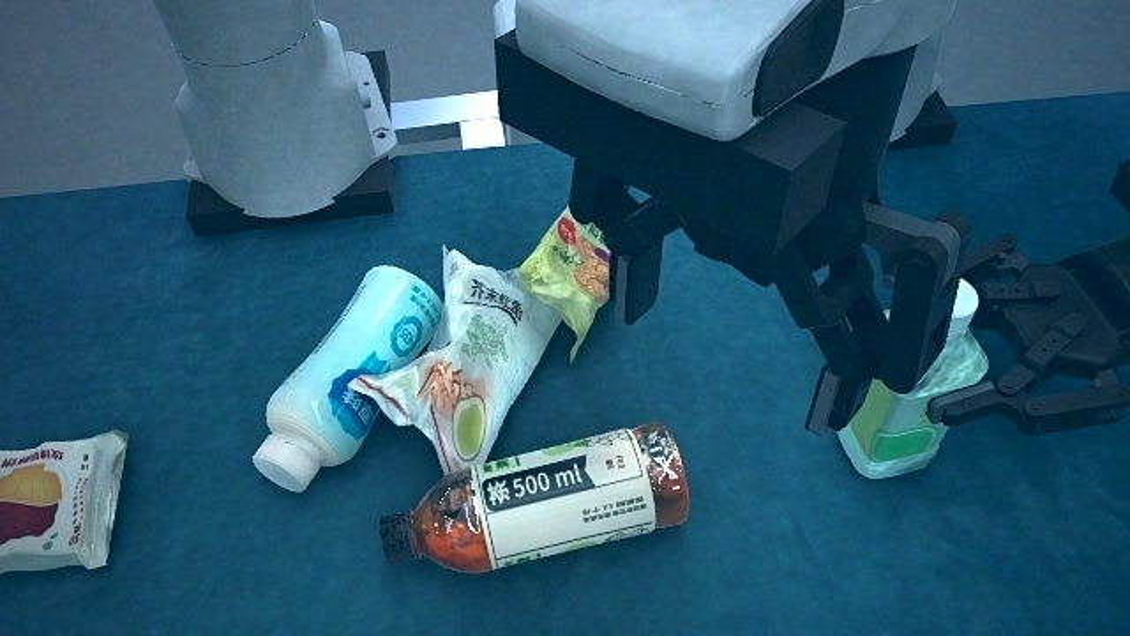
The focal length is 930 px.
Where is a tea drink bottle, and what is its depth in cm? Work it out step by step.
Position in the image: (615, 502)
Edges: (409, 535), (682, 469)
Size in the image = sqrt((682 - 409)^2 + (535 - 469)^2) = 281 px
True size ≈ 17.2 cm
Depth = focal length * true size / size in the image = 930 * 17.2 / 281 = 56.9 cm
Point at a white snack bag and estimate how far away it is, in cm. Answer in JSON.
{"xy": [493, 355], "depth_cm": 65.1}
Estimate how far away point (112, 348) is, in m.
0.724
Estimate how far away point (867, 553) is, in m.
0.594
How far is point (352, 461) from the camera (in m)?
0.652
